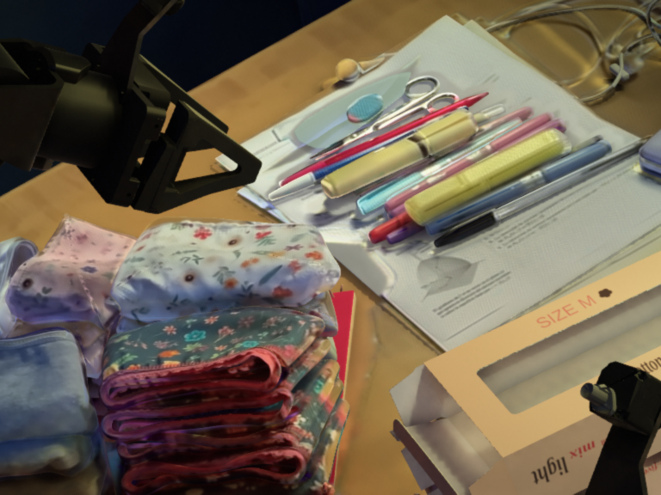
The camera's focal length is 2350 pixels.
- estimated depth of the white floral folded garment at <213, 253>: 1.44 m
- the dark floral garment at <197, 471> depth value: 1.37 m
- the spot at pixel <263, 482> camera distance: 1.37 m
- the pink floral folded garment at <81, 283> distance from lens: 1.43 m
